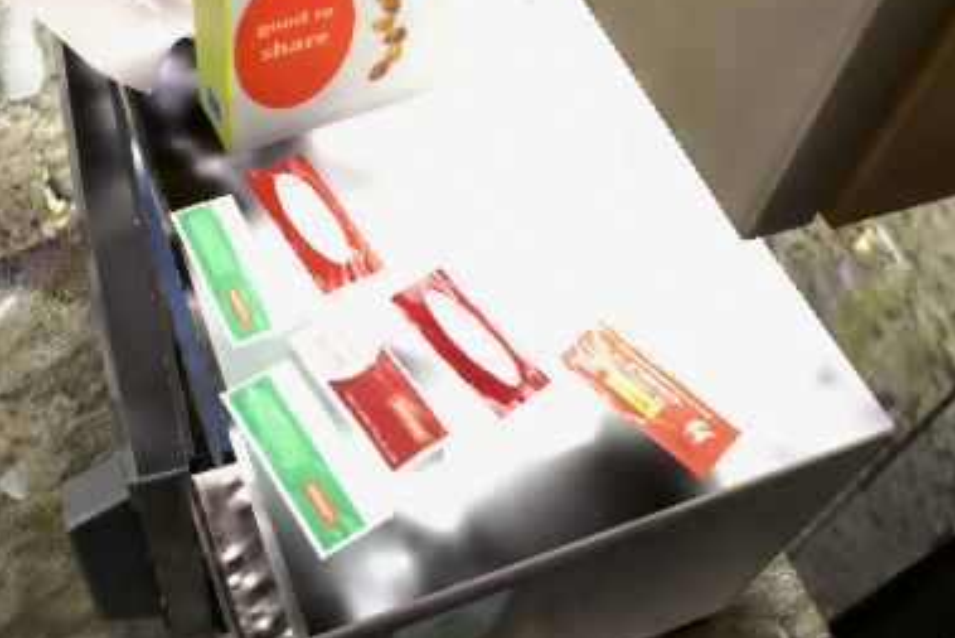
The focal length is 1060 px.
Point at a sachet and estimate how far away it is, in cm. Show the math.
Position in the image: (376, 382)
Edge pixels: (319, 320), (423, 458)
Apparent size = √((423 - 319)² + (458 - 320)²) = 173 px
Real size ≈ 8.6 cm
Depth = focal length · real size / apparent size = 1060 · 8.6 / 173 = 52.7 cm
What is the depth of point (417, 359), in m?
0.53
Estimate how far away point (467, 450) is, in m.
0.50
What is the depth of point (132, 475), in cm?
47.0
